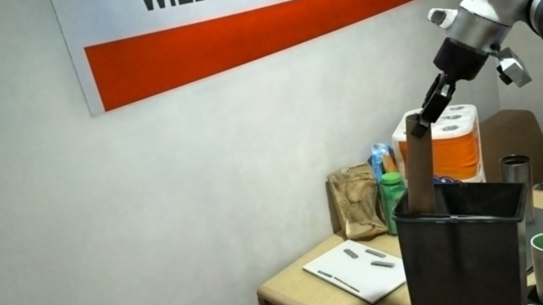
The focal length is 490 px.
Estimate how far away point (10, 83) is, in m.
1.02
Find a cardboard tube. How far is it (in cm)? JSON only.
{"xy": [417, 154], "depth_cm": 90.0}
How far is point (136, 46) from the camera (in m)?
1.18
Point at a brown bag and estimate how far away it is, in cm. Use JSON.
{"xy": [357, 226], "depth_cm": 158.2}
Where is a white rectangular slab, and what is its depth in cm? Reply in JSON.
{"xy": [346, 264], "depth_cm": 147.2}
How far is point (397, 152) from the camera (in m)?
1.62
